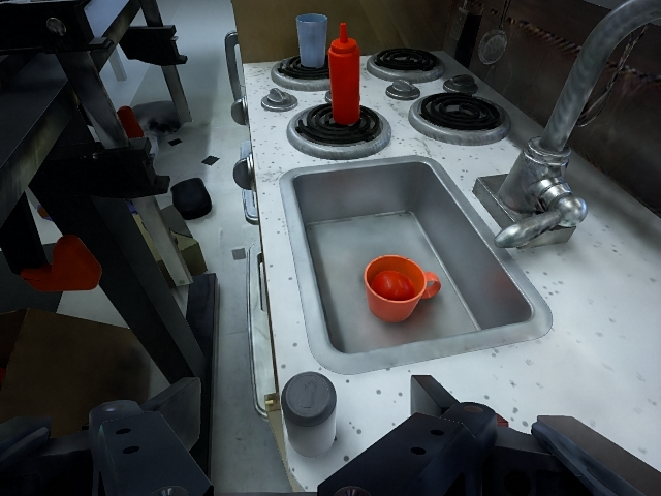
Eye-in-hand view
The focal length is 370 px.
the faucet handle at (563, 204)/the orange cup at (397, 262) farther from lens: The orange cup
the dark gray cylinder at (308, 390)/the sink basin at (469, 270) farther from lens: The sink basin
the spot at pixel (253, 291)/the spot at pixel (460, 407) farther from lens: The spot at pixel (253, 291)
the spot at pixel (528, 305)/the spot at pixel (372, 257) farther from lens: The spot at pixel (372, 257)
the spot at pixel (457, 50)/the red bottle at (342, 69) farther from lens: The spot at pixel (457, 50)
the spot at pixel (367, 329)/the spot at pixel (248, 307) farther from lens: The spot at pixel (248, 307)
3D distance between the sink basin at (469, 270) and the red bottle at (342, 69): 0.25 metres
the orange cup at (397, 262) to the dark gray cylinder at (308, 390) straight line: 0.20 metres
